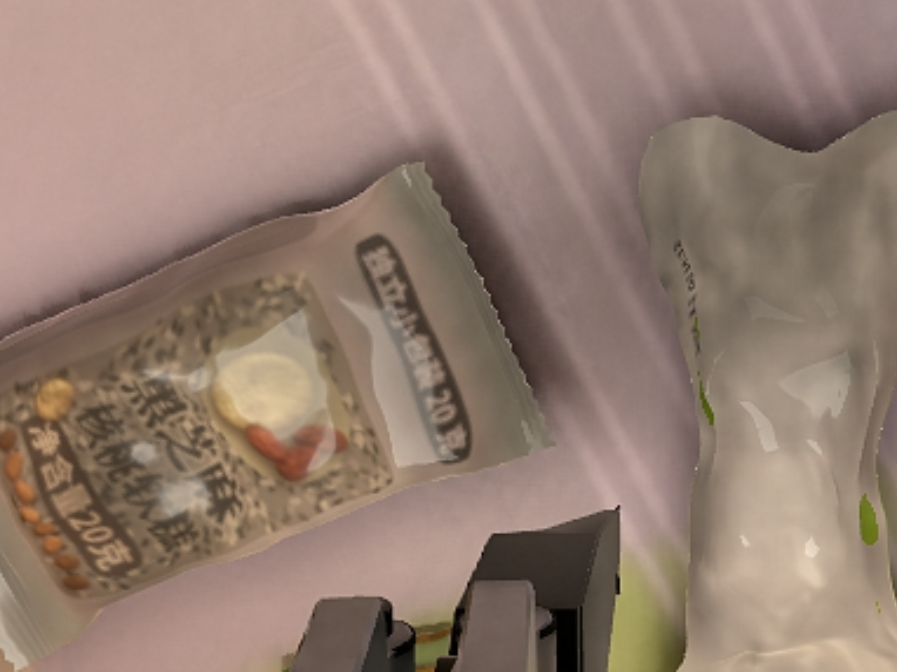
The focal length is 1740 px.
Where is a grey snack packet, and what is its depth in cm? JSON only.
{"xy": [247, 374], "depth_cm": 23.0}
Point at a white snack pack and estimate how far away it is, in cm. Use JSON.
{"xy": [792, 355], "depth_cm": 22.8}
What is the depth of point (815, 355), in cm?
22.7
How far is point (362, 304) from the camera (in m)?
0.23
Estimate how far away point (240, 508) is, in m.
0.23
